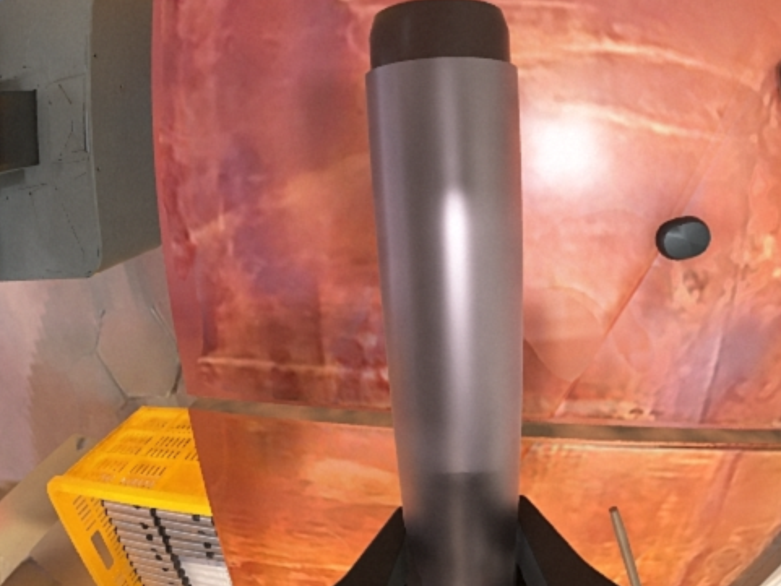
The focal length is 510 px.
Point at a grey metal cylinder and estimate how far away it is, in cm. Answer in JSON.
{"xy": [444, 354], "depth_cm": 7.3}
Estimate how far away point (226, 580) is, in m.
0.939
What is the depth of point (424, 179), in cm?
6.4
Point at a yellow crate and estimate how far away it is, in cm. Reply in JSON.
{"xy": [185, 492], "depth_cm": 75.9}
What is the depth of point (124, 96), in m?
0.610
